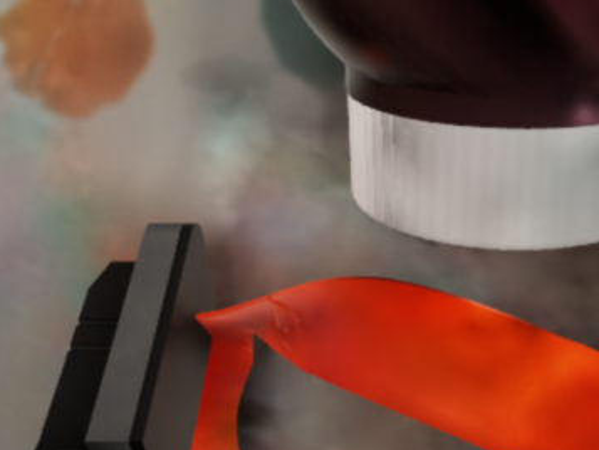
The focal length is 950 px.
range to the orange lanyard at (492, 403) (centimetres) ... 11.2
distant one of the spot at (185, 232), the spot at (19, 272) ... spot at (19, 272)
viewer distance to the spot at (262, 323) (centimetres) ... 13.3
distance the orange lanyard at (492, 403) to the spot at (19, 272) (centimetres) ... 9.1
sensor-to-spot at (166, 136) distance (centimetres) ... 15.7
